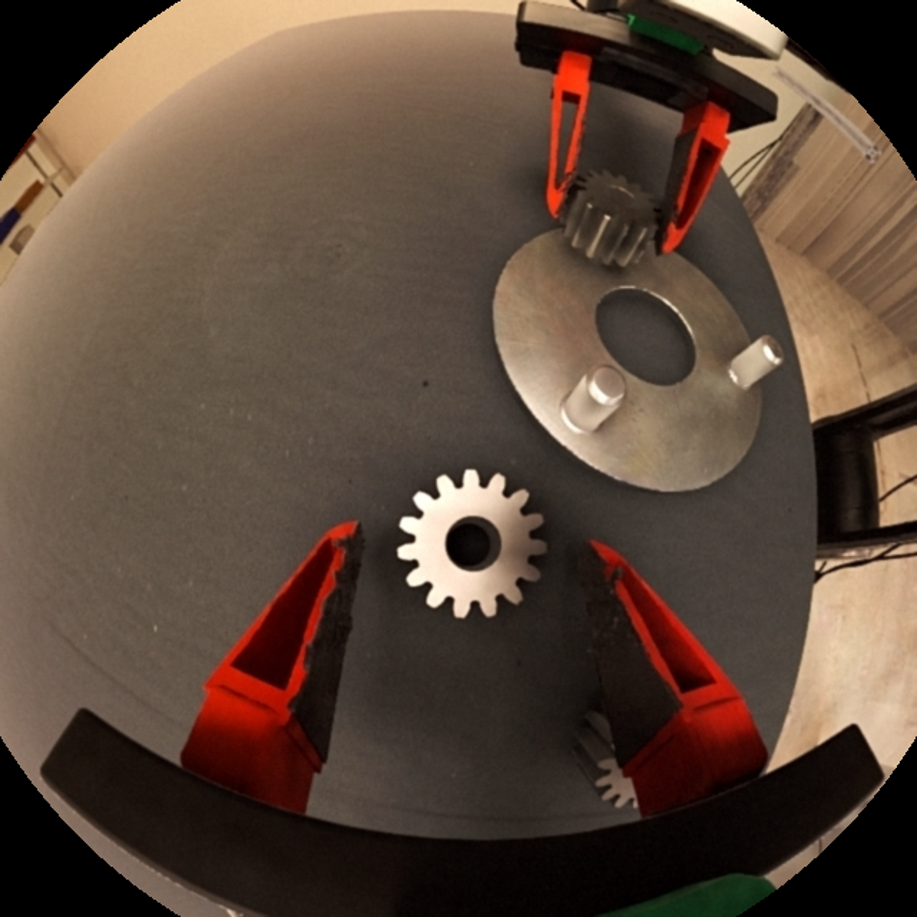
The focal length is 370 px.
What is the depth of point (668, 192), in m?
0.114
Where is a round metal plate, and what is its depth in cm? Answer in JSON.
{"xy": [704, 420], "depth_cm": 12.9}
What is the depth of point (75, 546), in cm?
11.5
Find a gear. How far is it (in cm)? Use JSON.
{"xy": [505, 563], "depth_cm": 9.8}
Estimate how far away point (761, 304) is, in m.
0.160
